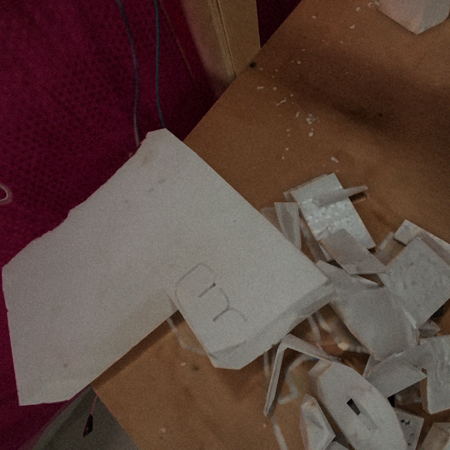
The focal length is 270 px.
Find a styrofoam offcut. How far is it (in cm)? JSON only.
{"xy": [319, 427], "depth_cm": 16.7}
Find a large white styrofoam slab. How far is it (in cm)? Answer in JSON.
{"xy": [220, 281], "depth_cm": 21.3}
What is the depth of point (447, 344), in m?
0.216
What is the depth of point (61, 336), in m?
0.244
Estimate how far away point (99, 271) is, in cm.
25.8
